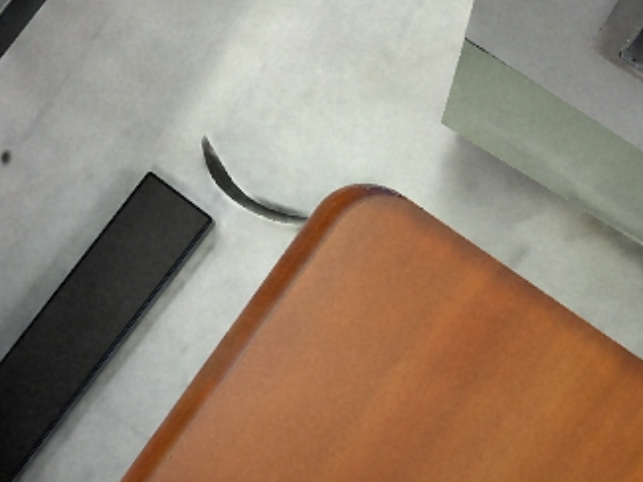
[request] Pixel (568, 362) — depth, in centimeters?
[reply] It's about 26.7 cm away.
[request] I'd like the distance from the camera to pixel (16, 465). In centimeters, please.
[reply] Its depth is about 96.2 cm.
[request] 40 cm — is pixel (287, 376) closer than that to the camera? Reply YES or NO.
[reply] YES.
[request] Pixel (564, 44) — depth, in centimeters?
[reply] Estimated at 64.1 cm.
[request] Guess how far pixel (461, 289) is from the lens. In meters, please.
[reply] It's about 0.270 m away.
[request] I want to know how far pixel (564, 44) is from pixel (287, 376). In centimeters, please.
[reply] About 41.6 cm.
